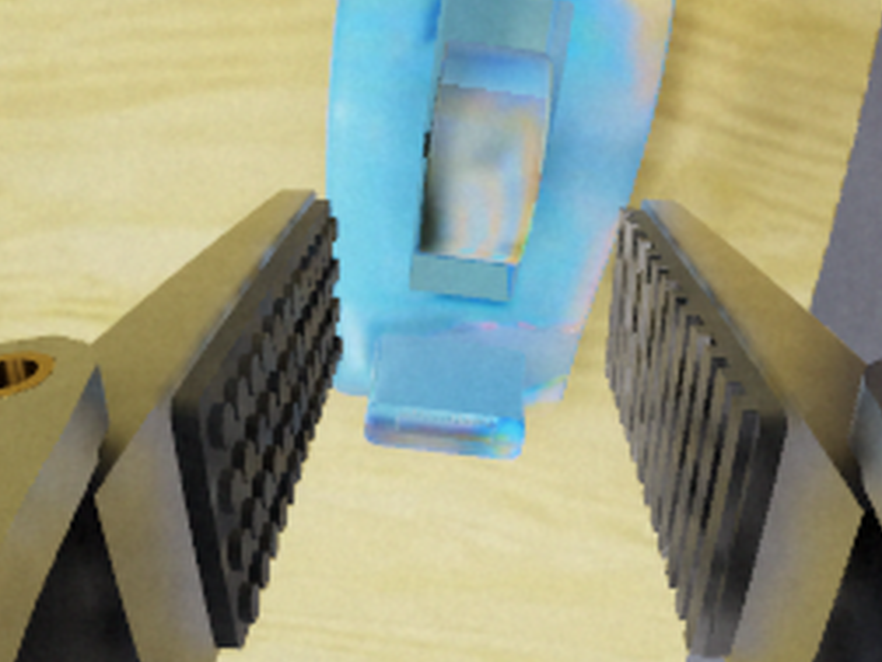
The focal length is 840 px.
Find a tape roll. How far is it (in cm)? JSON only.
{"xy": [470, 113], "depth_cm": 12.5}
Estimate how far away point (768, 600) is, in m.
0.055
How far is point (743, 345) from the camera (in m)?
0.062
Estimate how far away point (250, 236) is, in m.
0.080
